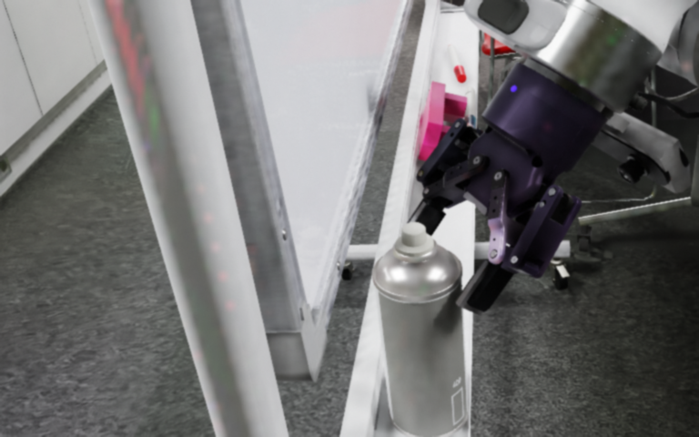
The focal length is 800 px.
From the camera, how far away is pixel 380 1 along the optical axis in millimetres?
699

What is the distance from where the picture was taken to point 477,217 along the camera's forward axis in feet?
6.935

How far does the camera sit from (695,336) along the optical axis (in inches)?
64.51

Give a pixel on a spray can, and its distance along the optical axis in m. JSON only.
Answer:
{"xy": [438, 400], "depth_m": 0.606}

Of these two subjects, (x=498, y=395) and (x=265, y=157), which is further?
(x=498, y=395)

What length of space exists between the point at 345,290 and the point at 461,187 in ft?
4.337

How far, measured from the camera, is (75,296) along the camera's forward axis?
2.017 meters

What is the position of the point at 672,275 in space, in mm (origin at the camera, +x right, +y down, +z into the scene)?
(731, 129, 1814)

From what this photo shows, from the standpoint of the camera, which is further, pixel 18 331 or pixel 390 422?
pixel 18 331

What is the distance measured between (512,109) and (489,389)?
1.132m

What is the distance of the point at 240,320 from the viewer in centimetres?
31.8

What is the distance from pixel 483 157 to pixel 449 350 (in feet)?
0.471

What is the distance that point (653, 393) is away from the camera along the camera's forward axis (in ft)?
4.988

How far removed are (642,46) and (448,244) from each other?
1.236ft

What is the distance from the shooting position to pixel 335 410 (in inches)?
62.19

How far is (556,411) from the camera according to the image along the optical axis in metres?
1.511

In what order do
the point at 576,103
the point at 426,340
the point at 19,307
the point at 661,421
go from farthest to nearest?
the point at 19,307 > the point at 661,421 > the point at 426,340 > the point at 576,103

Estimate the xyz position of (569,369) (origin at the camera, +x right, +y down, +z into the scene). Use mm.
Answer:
(440, 301, 1601)
